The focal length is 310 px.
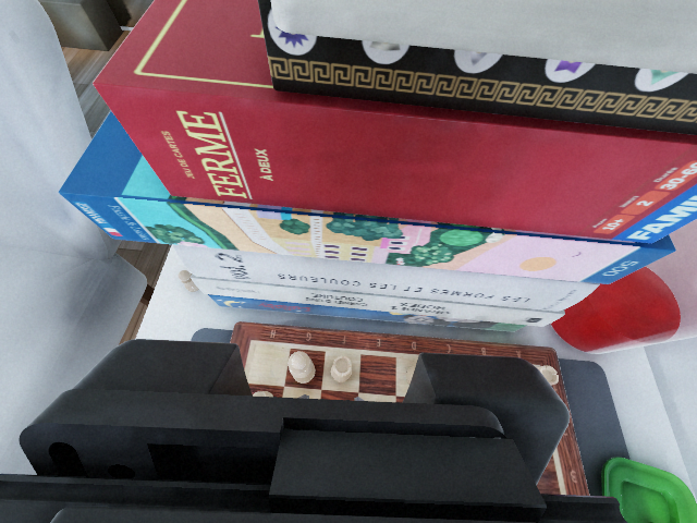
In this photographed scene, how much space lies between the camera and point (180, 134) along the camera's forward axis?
130 mm

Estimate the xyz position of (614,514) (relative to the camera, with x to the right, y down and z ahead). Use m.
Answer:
(0.032, 0.031, 0.038)

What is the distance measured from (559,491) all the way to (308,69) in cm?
31.2

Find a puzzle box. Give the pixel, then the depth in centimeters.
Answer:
[112, 189], 17.1 centimeters

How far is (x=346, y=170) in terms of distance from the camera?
0.462 ft

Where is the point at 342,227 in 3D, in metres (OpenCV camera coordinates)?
(-0.003, -0.019, 0.176)

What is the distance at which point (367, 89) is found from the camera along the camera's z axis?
0.363 feet

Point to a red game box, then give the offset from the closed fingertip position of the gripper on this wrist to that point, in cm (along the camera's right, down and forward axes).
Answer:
[236, 132], offset (-3.7, -12.3, -2.6)

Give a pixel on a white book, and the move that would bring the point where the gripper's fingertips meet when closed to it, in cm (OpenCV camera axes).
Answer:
[329, 279], offset (-0.6, -5.7, 8.0)

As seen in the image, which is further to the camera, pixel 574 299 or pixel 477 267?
pixel 574 299

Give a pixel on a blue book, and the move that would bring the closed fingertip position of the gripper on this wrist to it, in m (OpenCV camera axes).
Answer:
[450,321], offset (0.106, -0.012, 0.143)

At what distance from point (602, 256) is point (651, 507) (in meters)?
0.227

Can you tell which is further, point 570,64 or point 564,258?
point 564,258

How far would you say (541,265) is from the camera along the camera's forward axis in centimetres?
19.6

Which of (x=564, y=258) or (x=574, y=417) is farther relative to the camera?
(x=574, y=417)

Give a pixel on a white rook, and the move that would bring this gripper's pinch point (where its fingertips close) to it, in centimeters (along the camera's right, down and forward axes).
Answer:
(342, 372), offset (0.4, 1.1, 7.5)

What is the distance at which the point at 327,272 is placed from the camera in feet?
0.741

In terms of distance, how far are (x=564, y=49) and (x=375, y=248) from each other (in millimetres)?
152

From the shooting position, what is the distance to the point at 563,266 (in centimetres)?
19.5

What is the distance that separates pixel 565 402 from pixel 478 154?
0.241 m

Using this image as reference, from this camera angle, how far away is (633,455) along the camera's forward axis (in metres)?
0.266

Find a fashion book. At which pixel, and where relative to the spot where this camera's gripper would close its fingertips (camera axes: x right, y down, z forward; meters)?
[518,313], offset (0.150, -0.027, 0.104)

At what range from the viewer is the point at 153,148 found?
13.9 centimetres
